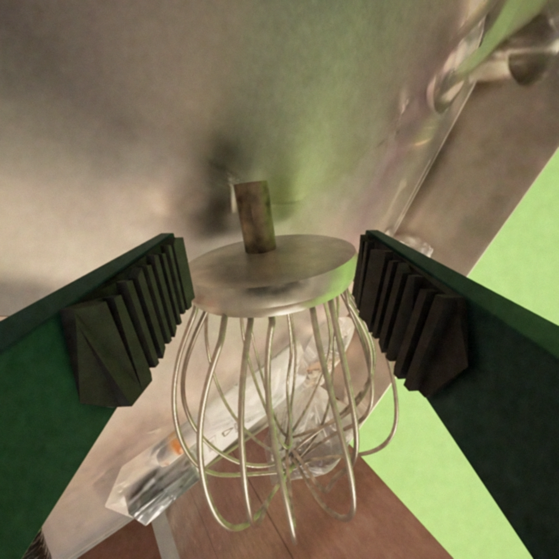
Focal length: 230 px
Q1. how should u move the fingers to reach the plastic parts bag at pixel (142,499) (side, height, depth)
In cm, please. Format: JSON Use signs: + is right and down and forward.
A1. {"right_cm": -16.3, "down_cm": 33.4, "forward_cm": 5.9}

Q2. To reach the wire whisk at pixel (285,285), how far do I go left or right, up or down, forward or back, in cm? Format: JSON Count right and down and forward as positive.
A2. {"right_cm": 0.6, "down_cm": 2.1, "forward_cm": 2.4}

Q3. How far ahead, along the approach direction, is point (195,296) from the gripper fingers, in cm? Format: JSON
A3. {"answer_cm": 3.6}

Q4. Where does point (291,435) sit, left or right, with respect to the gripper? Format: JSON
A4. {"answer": "right"}

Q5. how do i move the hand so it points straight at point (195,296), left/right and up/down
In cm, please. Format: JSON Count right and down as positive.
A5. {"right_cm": -4.2, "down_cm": 3.3}

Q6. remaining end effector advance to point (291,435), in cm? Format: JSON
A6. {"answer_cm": 8.5}

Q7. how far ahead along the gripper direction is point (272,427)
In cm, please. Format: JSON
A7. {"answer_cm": 0.5}

